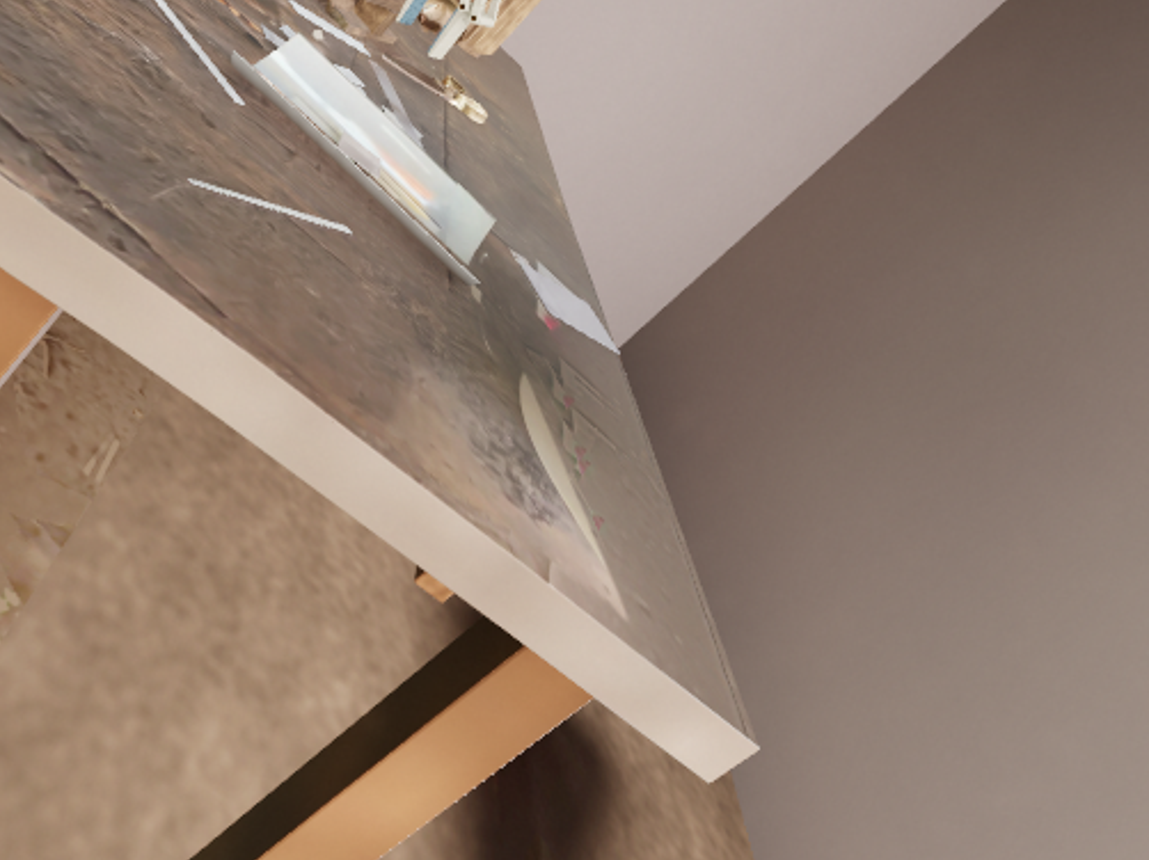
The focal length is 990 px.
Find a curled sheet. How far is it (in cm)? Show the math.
Pixel: (353, 115)
Opposite edges: (270, 53), (478, 249)
Apparent size = √((478 - 270)² + (249 - 53)²) = 286 px
Actual size ≈ 23.1 cm
Distance = focal length · actual size / apparent size = 990 · 23.1 / 286 = 80.0 cm
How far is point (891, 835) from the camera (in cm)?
205.2
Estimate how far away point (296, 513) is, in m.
1.959
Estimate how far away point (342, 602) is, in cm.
186.2
